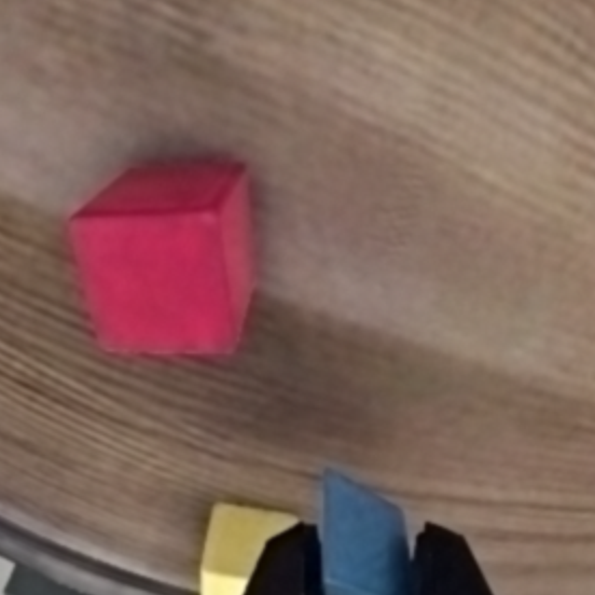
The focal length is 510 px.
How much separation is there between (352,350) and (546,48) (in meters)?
0.088

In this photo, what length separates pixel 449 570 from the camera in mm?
94

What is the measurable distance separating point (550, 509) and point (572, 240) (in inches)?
4.65

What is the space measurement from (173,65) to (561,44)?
0.085 m

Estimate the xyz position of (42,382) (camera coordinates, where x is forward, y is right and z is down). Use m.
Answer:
(0.150, -0.081, 0.030)

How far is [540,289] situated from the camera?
4.79 inches

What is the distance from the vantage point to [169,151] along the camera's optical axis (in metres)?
0.109

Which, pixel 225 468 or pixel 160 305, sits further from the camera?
pixel 225 468

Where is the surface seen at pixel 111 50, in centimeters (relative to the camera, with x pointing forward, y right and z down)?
(9.8, -4.2, -5.2)

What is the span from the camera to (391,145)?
10.5 cm

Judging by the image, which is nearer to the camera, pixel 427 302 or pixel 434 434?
pixel 427 302

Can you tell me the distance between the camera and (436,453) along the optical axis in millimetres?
154

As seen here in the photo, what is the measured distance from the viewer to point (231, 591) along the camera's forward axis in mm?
152

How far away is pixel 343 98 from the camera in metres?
0.100

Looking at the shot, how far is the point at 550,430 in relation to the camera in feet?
0.487

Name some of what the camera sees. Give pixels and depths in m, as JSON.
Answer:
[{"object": "red cube", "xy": [162, 292], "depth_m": 0.093}, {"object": "blue triangular block", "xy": [378, 565], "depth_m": 0.098}]

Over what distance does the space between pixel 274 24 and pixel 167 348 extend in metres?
0.069

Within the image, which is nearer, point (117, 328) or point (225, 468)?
point (117, 328)
